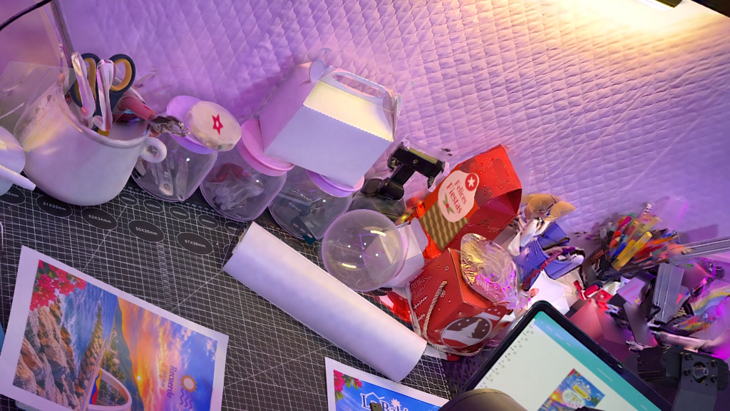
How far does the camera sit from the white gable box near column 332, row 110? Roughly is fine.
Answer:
2.1 meters
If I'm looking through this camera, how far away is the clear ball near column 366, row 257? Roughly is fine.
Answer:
2.2 meters
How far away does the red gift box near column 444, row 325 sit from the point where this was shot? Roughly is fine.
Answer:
2.2 meters
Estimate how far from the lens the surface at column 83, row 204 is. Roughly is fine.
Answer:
2.0 meters
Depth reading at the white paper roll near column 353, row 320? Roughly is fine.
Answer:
2.1 meters
